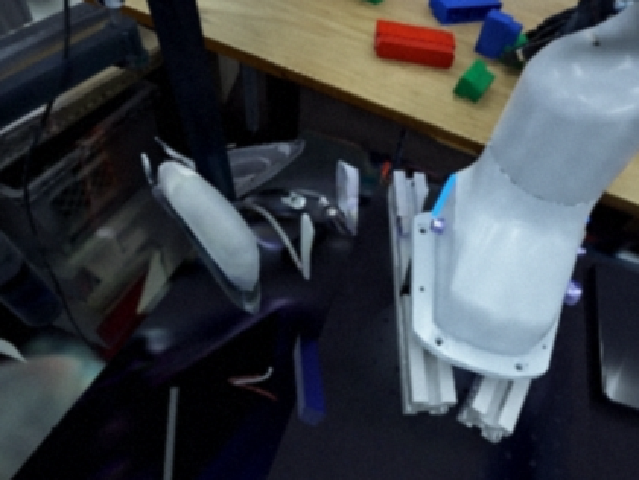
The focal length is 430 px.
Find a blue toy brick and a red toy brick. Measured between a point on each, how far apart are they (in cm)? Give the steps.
Blue toy brick: at (496, 38), depth ~ 71.1 cm
Red toy brick: at (397, 48), depth ~ 66.4 cm
Gap across the image ~ 16.9 cm
Depth gap = 71.1 - 66.4 = 4.7 cm
Total distance = sqrt(gap across the image**2 + depth gap**2) = sqrt(16.9**2 + 4.7**2) = 17.5 cm
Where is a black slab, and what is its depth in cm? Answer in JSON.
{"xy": [635, 337], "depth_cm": 53.5}
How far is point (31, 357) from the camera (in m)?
1.06
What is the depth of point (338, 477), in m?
0.39
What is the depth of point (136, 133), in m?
1.01
